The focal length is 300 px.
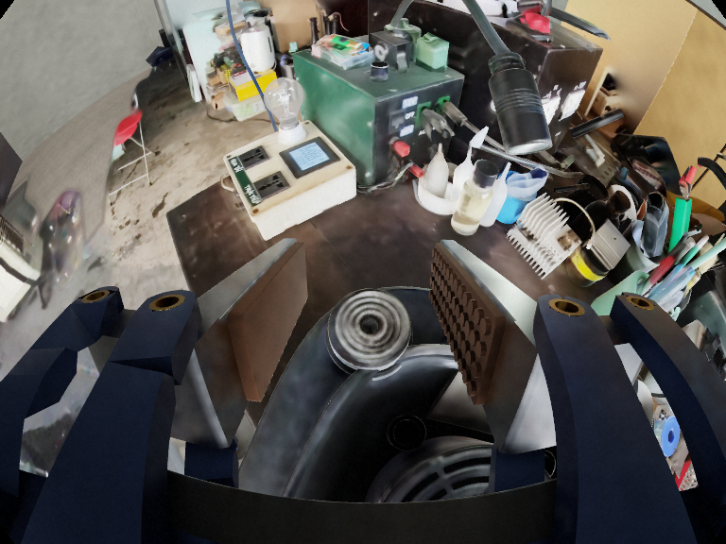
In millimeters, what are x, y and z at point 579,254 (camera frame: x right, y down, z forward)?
(313, -25, 363)

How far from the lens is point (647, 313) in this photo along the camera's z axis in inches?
1.33

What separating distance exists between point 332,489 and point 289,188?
360mm

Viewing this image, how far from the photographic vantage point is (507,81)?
0.548 ft

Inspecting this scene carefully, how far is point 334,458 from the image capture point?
13.0 centimetres

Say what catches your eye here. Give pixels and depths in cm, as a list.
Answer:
- pale yellow liquid bottle (479, 178): 33.6 cm
- small dark grey box (401, 52): 32.7 cm
- black gooseneck work light (511, 102): 17.0 cm
- cream socket power meter box (281, 186): 39.7 cm

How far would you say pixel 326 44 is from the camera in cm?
35.9

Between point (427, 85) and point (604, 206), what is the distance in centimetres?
30.5

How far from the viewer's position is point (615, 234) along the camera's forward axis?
327 mm

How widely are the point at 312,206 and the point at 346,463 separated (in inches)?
13.88

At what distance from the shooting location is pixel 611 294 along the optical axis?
0.317 m

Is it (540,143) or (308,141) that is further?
(308,141)

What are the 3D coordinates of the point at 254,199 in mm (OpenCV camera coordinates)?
(-147, -98, 389)

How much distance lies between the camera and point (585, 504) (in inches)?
0.44

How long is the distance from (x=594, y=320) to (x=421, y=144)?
1.442 ft

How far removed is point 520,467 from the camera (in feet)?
0.130

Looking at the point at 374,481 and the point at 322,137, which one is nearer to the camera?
the point at 374,481

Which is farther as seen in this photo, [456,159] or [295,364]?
[456,159]
